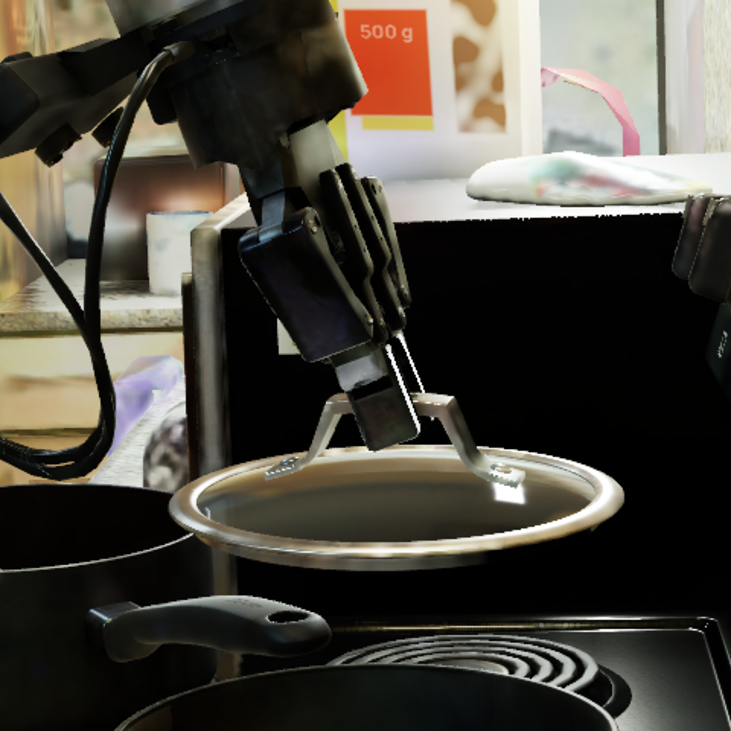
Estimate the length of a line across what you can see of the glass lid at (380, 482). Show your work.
Physical size ≈ 16.9 cm
Edges: (192, 482), (616, 482)
Size in the image = 616 − 192 = 424 px
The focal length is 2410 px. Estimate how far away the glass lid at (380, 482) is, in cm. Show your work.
Depth = focal length × physical size ÷ size in the image = 2410 × 16.9 ÷ 424 = 96.1 cm
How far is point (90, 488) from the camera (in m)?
1.348
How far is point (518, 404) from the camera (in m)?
1.446
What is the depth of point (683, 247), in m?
1.297
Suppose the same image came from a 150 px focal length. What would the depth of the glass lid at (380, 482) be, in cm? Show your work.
Depth = focal length × physical size ÷ size in the image = 150 × 16.9 ÷ 424 = 6.0 cm
